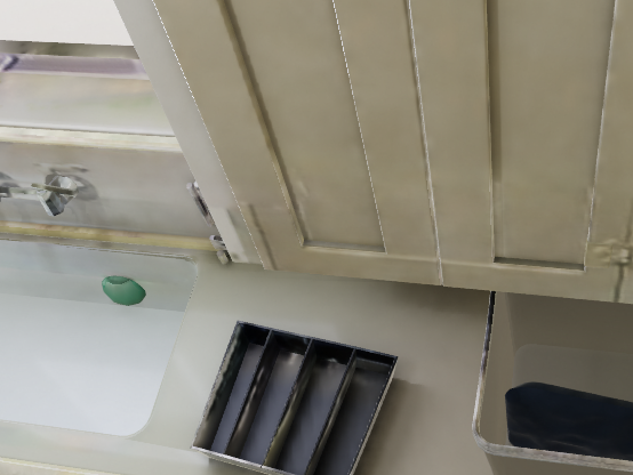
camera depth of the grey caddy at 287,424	1314mm.
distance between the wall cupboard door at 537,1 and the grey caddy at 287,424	810mm.
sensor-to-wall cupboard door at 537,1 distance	669mm.
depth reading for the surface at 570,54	703mm.
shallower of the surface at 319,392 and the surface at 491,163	The surface at 491,163.
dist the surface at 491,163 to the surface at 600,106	124mm.
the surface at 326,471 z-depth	1279mm.
